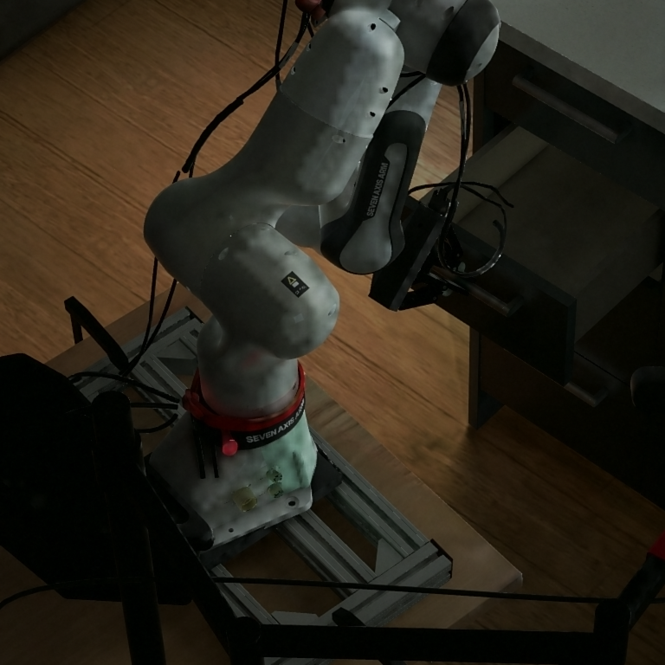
The z-distance from the camera to the spot at pixel <566, 307> is 2.93 m.
The z-distance from the camera to the spot at pixel <118, 544> is 2.09 m.
From the look of it, the spot at pixel <435, 336> is 3.85 m from the camera.
Seen from the camera, the spot at pixel <235, 351> lies at a depth of 2.45 m.
The z-distance from the camera to the spot at pixel <529, 47> is 2.99 m.
